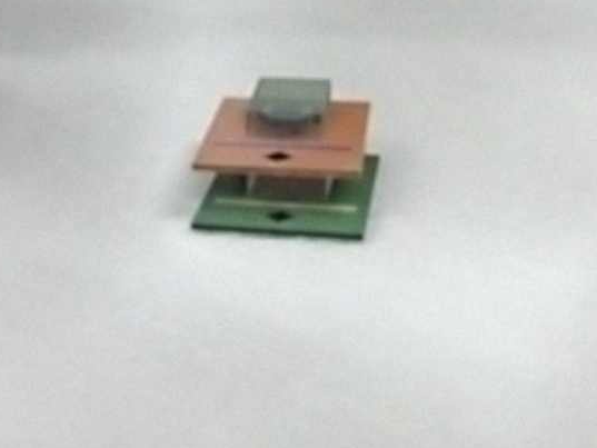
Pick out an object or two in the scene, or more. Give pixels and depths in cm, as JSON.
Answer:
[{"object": "orange blister package", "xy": [300, 129], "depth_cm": 45.8}]

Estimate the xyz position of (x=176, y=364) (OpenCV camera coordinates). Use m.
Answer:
(-0.031, 0.036, 0.351)

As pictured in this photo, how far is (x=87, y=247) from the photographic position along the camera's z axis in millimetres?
417

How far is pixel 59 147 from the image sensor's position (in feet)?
1.642

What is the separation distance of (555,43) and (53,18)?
0.245 m

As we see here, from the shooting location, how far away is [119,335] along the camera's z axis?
1.197 ft

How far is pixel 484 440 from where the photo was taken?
0.322 m

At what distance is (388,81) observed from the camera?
579mm

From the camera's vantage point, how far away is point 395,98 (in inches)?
21.96

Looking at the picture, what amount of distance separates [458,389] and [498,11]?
15.01 inches

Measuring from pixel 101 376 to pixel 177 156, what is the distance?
16.1 cm

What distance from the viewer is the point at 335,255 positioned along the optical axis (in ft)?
1.361

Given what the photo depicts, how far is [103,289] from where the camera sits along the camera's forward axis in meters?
0.390

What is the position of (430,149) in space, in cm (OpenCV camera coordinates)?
(4.8, -2.7, 50.2)
